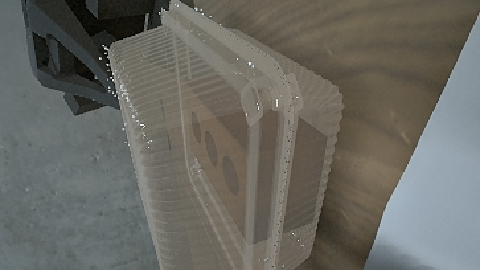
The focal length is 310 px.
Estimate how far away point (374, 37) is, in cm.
10.5
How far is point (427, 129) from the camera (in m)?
0.090
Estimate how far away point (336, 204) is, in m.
0.147
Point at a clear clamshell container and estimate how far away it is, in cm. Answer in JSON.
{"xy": [212, 195], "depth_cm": 11.3}
